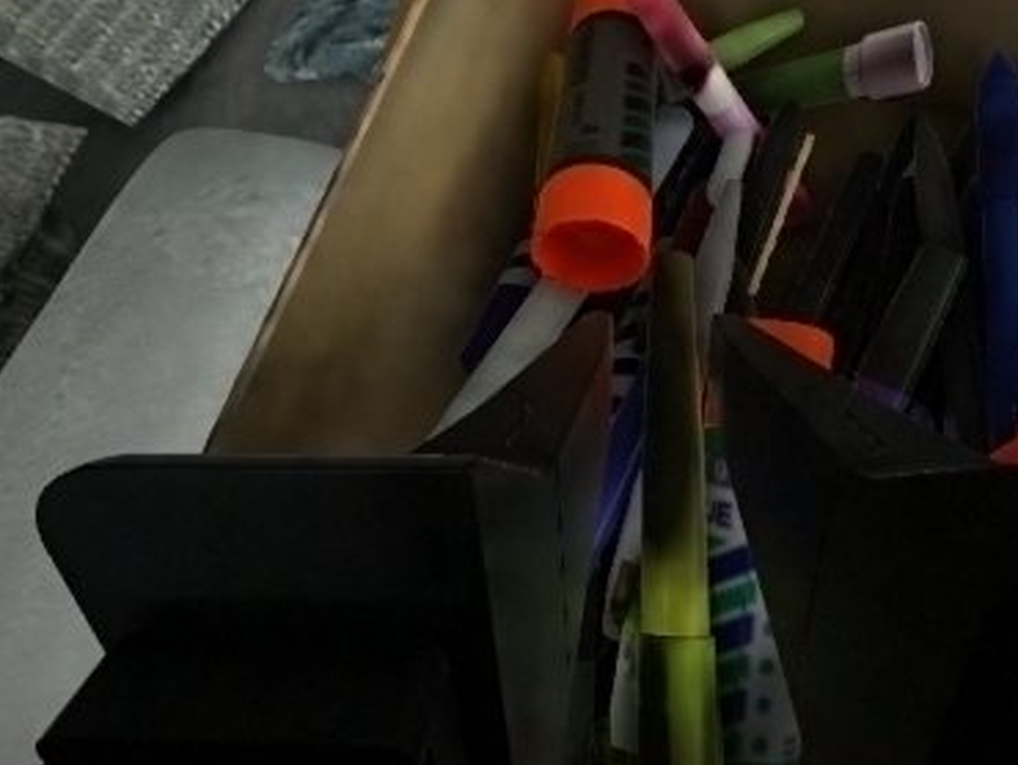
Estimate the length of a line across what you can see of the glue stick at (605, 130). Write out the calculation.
Actual size ≈ 2.4 cm
Edge pixels: (553, 126), (654, 135)
Apparent size = √((654 - 553)² + (135 - 126)²) = 101 px
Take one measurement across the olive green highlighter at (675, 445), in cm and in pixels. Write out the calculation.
Actual size ≈ 7.7 cm
Edge pixels: (675, 251), (675, 635)
Apparent size = 635 - 251 = 384 px
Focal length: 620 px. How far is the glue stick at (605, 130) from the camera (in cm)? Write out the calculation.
Depth = focal length × actual size / apparent size = 620 × 2.4 / 101 = 14.7 cm
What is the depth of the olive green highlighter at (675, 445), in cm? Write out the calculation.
Depth = focal length × actual size / apparent size = 620 × 7.7 / 384 = 12.4 cm
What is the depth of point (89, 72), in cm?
94.9
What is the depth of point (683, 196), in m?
0.18
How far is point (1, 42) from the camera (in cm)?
92.4
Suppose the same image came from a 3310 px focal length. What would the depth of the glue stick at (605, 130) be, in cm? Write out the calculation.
Depth = focal length × actual size / apparent size = 3310 × 2.4 / 101 = 78.7 cm
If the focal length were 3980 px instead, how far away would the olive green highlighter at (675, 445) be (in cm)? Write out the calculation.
Depth = focal length × actual size / apparent size = 3980 × 7.7 / 384 = 79.8 cm
